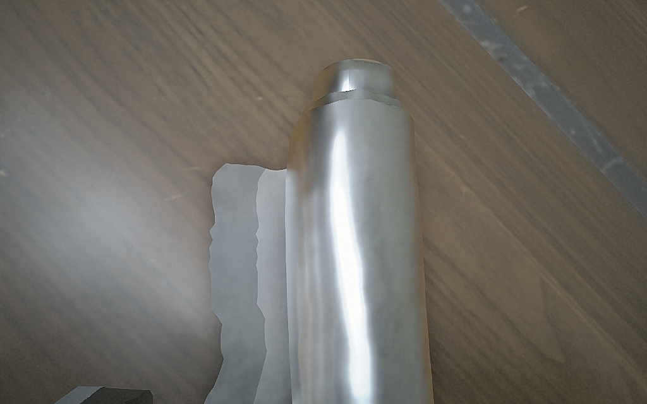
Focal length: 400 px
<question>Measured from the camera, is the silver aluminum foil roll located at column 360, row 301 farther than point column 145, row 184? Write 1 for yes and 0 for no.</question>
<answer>0</answer>
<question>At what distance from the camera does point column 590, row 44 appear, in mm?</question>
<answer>Point column 590, row 44 sits 231 mm from the camera.</answer>
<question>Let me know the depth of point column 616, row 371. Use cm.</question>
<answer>The distance from the camera to point column 616, row 371 is 19.4 cm.</answer>
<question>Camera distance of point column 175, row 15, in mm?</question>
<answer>From the viewpoint of this photo, point column 175, row 15 is 185 mm away.</answer>
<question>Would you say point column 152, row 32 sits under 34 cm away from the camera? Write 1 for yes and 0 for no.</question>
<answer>1</answer>
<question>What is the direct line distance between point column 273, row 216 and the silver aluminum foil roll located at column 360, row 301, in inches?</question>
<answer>The 3D distance between point column 273, row 216 and the silver aluminum foil roll located at column 360, row 301 comes to 2.4 in.</answer>
